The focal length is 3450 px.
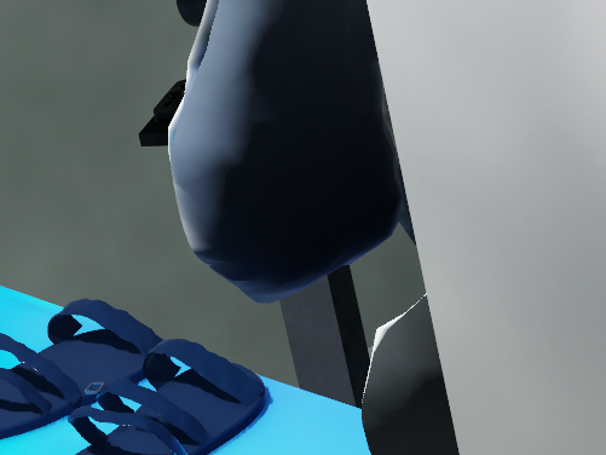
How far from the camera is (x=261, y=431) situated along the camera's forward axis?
2489mm

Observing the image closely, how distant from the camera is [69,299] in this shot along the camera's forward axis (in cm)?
397.1

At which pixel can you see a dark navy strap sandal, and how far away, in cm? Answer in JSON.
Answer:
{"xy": [18, 403], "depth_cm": 258.1}

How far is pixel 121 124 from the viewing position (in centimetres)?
395.8

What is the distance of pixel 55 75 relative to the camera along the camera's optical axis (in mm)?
3886

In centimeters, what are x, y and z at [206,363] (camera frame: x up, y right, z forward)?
(-9.9, -7.1, 251.6)

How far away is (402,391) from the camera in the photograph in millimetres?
1511

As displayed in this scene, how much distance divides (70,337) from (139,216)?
4.421ft

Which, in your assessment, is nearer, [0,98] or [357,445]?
[357,445]

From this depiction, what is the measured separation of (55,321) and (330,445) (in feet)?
0.984

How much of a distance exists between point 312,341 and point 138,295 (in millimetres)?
993

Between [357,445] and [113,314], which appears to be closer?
[357,445]

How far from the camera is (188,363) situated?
251.7 cm

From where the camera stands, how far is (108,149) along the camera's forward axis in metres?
3.955

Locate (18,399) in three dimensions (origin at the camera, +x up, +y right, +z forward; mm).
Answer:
(-129, -213, 2586)

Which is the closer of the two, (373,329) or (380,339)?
(380,339)

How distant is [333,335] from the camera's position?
3.048m

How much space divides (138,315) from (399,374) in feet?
8.327
